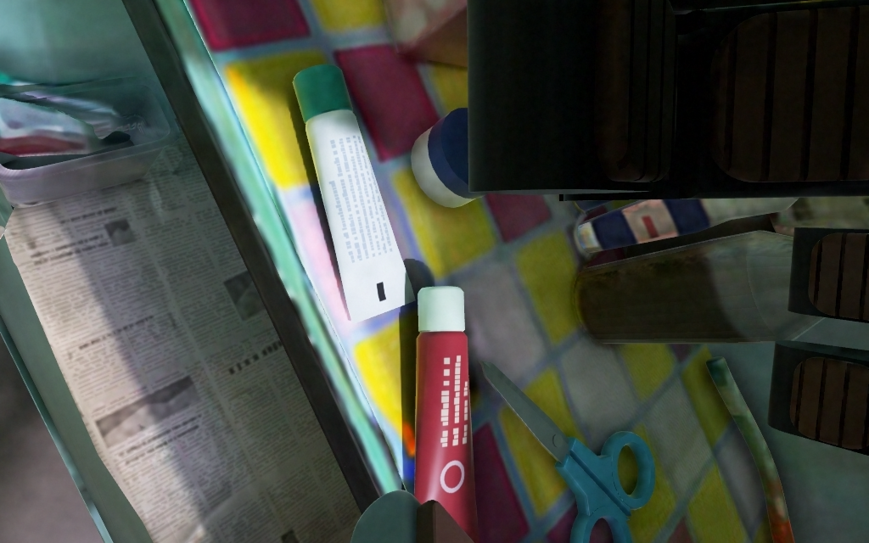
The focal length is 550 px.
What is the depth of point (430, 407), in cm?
17.8
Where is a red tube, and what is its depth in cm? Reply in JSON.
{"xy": [450, 431], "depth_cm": 17.9}
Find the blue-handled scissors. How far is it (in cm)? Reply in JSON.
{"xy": [608, 491], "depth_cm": 22.6}
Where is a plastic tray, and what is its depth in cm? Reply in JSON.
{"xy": [75, 148], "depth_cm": 39.2}
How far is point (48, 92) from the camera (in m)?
0.396
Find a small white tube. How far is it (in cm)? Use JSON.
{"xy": [384, 279], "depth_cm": 18.6}
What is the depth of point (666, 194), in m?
0.066
